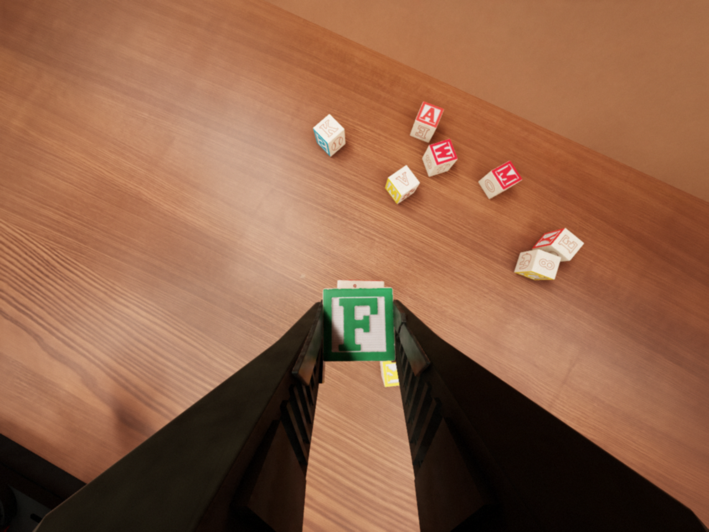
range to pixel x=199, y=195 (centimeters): 30.5
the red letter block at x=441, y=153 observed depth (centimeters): 27.7
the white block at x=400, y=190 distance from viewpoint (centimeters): 27.1
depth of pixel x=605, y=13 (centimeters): 19.7
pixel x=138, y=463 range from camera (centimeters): 3.0
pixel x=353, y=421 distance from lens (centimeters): 27.8
